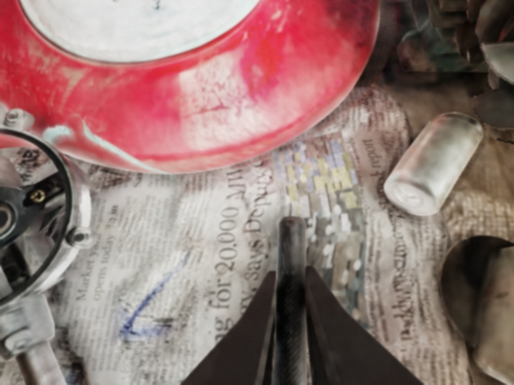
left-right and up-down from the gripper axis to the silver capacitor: 76 millimeters to the right; 48 millimeters up
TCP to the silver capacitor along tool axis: 43 millimeters
